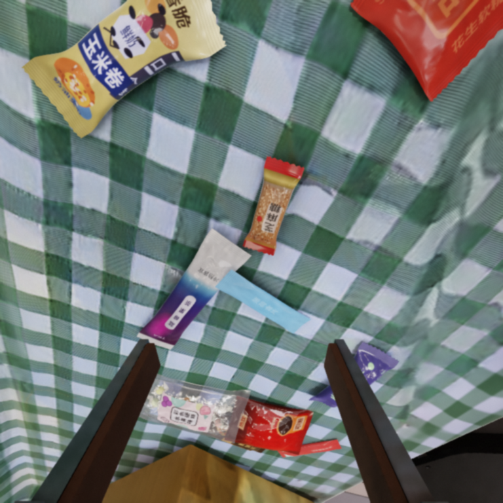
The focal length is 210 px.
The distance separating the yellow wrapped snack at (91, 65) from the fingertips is seventeen centimetres.
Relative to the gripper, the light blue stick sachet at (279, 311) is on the right.
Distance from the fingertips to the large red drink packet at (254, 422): twenty-five centimetres.
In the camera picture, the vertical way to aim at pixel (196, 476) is down.
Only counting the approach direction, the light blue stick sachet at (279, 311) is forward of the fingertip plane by nine centimetres.
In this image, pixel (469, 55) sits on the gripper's right.
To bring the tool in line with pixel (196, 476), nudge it left.
